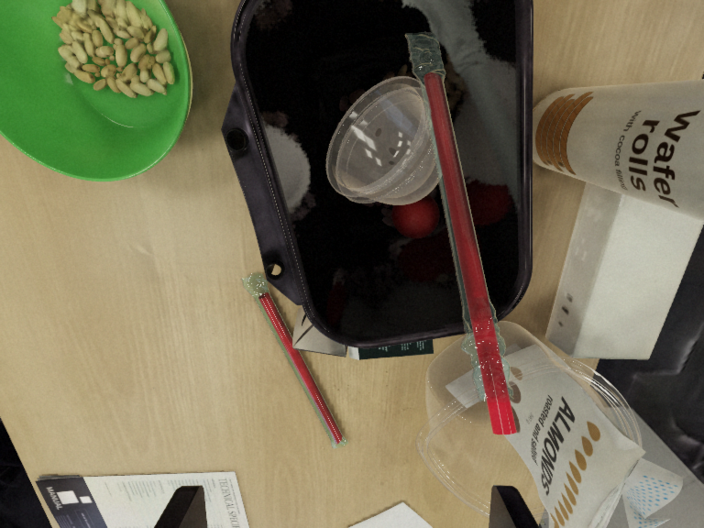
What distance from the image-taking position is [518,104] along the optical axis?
0.166m

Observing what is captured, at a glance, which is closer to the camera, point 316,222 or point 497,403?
point 497,403

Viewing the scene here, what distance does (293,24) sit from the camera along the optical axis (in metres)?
0.204

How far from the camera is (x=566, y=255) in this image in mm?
369

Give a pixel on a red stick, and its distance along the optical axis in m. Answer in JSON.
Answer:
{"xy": [283, 336], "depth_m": 0.398}

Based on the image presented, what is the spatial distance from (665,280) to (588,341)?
0.083 metres

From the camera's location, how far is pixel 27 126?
27.8cm

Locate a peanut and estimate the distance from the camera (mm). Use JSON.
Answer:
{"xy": [145, 75], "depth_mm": 299}

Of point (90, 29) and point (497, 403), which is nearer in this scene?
point (497, 403)

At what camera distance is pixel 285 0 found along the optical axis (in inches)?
6.70

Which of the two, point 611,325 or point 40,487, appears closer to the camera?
point 611,325

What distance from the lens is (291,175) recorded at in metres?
0.208

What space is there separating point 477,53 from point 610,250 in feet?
0.701

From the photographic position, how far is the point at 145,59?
0.294 m

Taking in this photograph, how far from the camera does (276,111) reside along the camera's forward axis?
0.202 metres

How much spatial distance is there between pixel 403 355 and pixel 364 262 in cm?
10.1

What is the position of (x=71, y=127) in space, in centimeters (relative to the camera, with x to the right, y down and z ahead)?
(-23.2, -11.2, 30.1)

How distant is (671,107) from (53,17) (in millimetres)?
414

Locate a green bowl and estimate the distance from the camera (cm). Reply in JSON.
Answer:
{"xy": [111, 135], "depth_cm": 31.5}

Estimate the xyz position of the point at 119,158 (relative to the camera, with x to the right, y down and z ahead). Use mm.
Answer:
(-192, -87, 301)
